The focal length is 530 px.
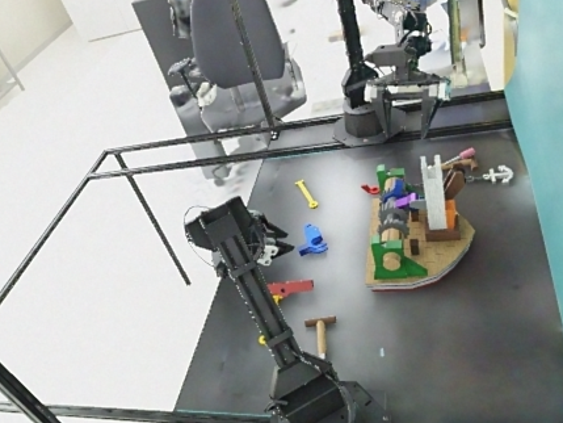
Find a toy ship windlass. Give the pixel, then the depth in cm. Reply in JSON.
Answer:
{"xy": [391, 223], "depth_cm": 108.4}

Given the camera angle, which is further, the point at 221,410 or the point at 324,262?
the point at 324,262

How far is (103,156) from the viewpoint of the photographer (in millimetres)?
1920

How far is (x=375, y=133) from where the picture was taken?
1.488 meters

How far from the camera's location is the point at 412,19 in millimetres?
993

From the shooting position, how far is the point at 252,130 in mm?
1763

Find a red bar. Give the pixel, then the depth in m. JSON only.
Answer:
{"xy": [305, 284], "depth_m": 1.147}

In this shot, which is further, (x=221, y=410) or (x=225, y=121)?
(x=225, y=121)

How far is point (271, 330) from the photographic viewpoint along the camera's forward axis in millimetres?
785

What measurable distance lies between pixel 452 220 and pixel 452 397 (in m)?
0.361

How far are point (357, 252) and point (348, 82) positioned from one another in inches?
19.26

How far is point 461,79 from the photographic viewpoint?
5.584 ft

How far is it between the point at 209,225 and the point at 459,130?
0.937 meters

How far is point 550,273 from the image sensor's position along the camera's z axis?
1.046 meters

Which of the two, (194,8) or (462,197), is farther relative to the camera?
(194,8)

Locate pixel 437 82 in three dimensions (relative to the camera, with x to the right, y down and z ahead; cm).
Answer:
(28.6, -23.7, 98.9)

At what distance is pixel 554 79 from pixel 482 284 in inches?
15.88

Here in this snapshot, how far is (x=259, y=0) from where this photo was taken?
2.083 meters

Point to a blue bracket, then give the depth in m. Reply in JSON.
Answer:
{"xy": [303, 250], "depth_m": 1.257}

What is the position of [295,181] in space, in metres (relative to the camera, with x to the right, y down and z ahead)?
(0.040, -0.083, 1.503)
